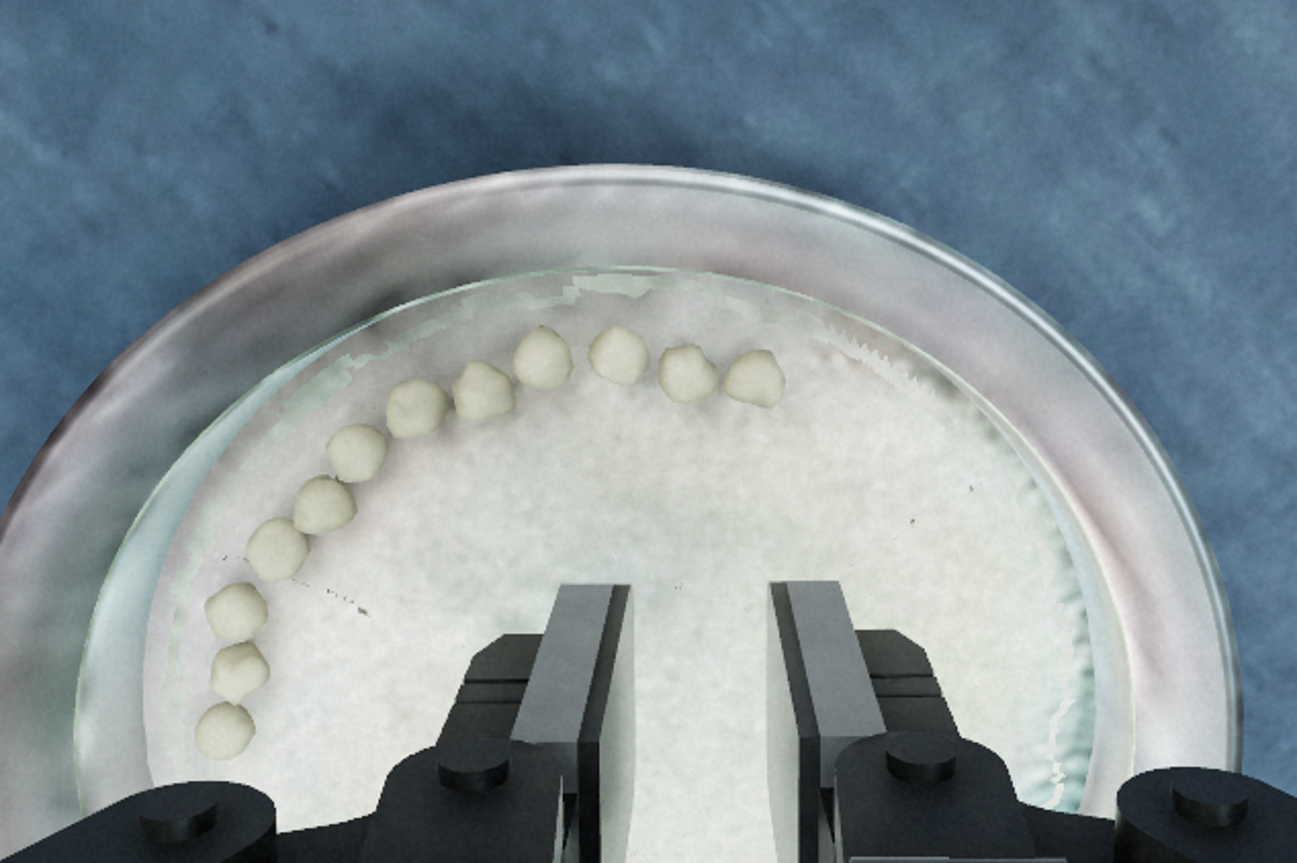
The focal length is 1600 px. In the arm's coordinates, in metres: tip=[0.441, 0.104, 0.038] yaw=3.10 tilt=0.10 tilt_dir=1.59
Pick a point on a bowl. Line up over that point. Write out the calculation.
Bowl: at (109, 602)
Spot straight below the gripper: (698, 550)
Error right in the image ≈ -0.063 m
Error up in the image ≈ 0.000 m
Image right, in the arm's axes = (cos(yaw), sin(yaw)) = (cos(3.10), sin(3.10)) = (-0.999, 0.042)
Image up, in the arm's axes = (-sin(yaw), cos(yaw)) = (-0.042, -0.999)
Move = error right * image right + error up * image up = -0.063 * (-0.999, 0.042) + 0.000 * (-0.042, -0.999) = (0.063, -0.003) m
New position = tip + move = (0.441, 0.104) + (0.063, -0.003) = (0.504, 0.101) m
Length of the move = sqrt(0.063^2 + (-0.003)^2) = 0.063 m
Lined up already (within 0.02 m)? 0.063 >= 0.02, so no
